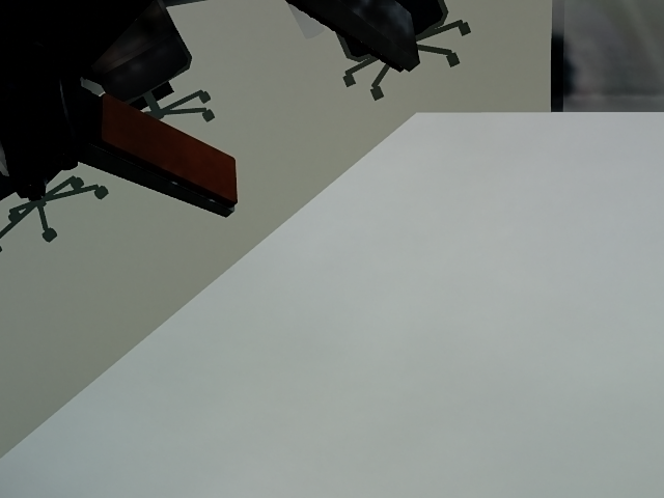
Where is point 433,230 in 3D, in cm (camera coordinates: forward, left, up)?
(180.9, -16.8, 3.0)

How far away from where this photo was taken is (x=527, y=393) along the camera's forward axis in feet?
4.392

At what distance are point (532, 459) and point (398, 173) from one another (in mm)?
919

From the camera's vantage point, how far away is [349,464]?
4.490ft

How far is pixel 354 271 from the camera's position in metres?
1.805

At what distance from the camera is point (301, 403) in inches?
60.39

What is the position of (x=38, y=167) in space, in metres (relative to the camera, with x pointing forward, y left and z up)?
(0.330, 0.089, 0.025)

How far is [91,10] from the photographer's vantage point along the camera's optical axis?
0.287 meters

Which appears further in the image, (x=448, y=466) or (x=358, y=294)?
(x=358, y=294)

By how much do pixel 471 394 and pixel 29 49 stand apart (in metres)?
1.151

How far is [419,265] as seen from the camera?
172.9 cm

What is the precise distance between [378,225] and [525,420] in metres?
0.679

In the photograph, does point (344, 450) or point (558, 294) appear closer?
point (344, 450)

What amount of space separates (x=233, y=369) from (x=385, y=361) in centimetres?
28.1

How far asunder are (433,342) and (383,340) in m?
0.090

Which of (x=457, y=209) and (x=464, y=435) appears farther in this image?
(x=457, y=209)

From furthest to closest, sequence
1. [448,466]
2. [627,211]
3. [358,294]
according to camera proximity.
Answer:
[358,294] > [627,211] > [448,466]

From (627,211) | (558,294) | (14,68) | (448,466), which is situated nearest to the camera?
(14,68)

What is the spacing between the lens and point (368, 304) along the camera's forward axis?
66.55 inches

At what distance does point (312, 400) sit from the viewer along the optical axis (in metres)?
1.526

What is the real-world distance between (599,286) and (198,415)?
611mm

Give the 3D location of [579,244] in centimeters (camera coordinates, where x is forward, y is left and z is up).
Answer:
(158.1, -35.7, 0.7)

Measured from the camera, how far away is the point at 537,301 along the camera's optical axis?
150.1cm
